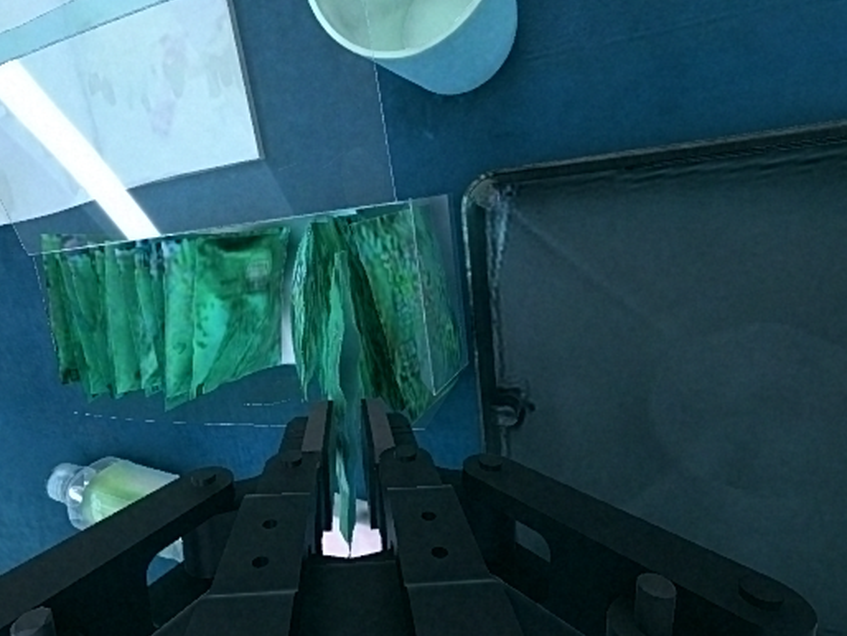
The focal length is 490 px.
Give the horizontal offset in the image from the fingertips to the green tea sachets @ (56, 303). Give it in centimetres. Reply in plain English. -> Close to 18.3cm left.
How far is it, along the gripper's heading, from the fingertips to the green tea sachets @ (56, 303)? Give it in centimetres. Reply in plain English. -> 17.4cm from the fingertips.
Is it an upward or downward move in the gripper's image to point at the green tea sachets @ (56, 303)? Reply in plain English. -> In the picture, up.
